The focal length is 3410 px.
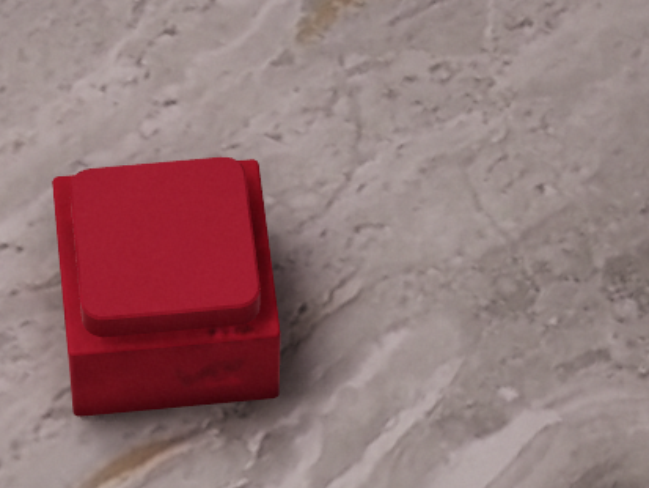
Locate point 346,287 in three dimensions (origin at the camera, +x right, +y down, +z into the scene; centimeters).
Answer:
(0.3, 0.7, 53.2)

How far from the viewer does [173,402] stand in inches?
20.41

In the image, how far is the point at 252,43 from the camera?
556 millimetres

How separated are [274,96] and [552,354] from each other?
0.211 ft

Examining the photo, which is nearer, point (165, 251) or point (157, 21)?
point (165, 251)

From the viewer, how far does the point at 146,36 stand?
1.826 ft

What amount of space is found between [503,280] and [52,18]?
8.8 cm

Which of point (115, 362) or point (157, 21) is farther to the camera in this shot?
point (157, 21)

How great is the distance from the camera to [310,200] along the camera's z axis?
54.1 centimetres

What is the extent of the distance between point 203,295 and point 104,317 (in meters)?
0.015

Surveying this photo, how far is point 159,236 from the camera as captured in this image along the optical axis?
50.7 cm

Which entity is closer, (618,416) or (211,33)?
(618,416)

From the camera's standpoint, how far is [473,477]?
515mm

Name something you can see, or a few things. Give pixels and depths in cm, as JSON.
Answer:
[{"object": "red toy brick", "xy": [132, 318], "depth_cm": 50.1}]

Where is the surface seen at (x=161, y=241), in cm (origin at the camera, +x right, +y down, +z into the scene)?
(-2.4, 0.0, 50.7)

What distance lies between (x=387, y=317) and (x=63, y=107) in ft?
0.212

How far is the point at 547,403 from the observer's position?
522mm

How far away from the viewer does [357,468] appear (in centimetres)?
51.6
